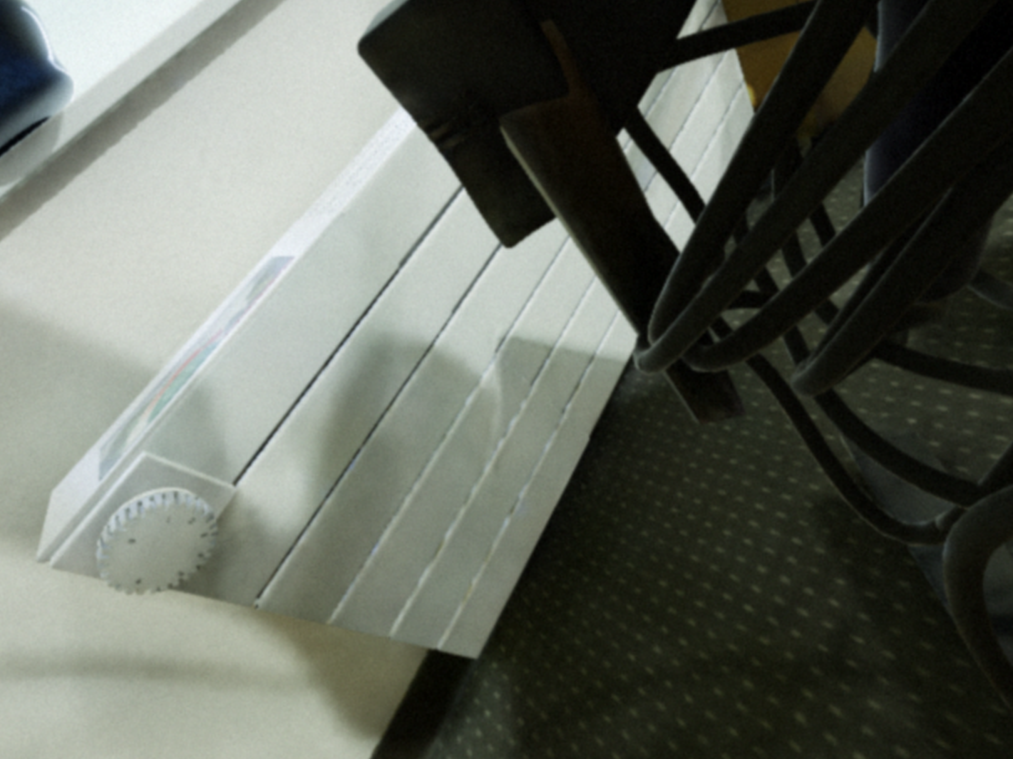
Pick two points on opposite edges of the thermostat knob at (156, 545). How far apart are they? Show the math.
Physical size ≈ 6.0 cm
Opposite edges: (138, 501), (174, 586)
Size in the image = √((174 − 138)² + (586 − 501)²) = 92 px
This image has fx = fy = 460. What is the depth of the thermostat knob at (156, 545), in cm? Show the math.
Distance from the camera = focal length × physical size / size in the image = 460 × 6.0 / 92 = 30.0 cm
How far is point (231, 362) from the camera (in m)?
0.342
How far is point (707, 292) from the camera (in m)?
0.090
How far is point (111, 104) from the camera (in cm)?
36.0
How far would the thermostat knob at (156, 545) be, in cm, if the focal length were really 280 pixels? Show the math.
Distance from the camera = focal length × physical size / size in the image = 280 × 6.0 / 92 = 18.3 cm
